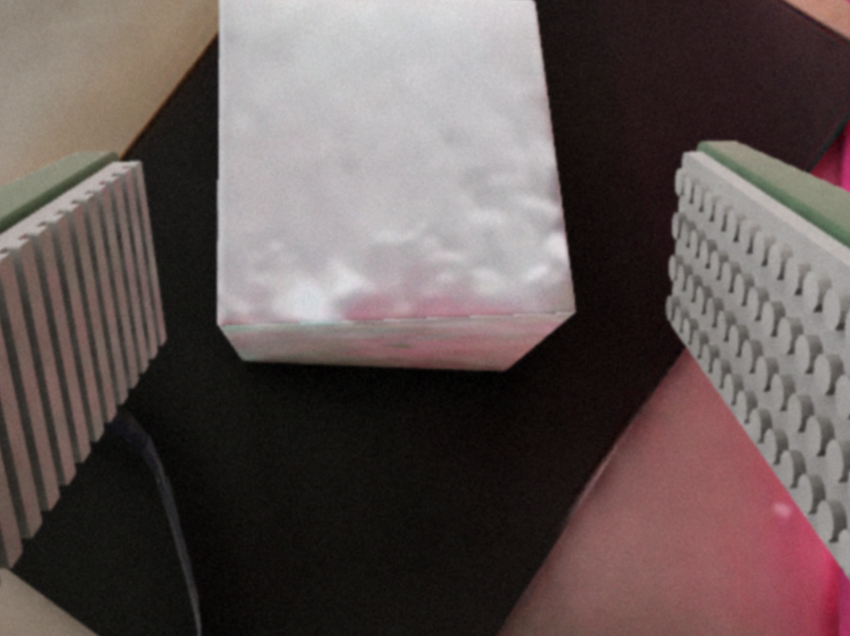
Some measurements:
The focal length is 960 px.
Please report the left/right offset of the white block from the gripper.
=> The lateral offset of the white block from the gripper fingertips is 4 mm to the right.
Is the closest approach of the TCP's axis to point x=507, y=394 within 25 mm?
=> No.
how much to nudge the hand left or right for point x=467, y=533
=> The lateral move that lines the hand up with point x=467, y=533 is 8 mm to the right.
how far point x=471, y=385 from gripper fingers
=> Distance from the claw tips to point x=471, y=385 is estimated at 67 mm.
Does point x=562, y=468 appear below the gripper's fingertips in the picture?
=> Yes.
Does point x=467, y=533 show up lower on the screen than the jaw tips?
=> Yes.
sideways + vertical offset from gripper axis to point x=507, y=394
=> The in-plane displacement from the gripper axis to point x=507, y=394 amounts to 16 mm to the right and 44 mm down.
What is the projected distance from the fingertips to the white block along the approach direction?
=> In the pointing direction, the distance still to close between the jaws and the white block is 25 mm.
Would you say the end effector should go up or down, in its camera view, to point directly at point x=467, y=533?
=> To point right at point x=467, y=533, the image-frame shift for the gripper is down.
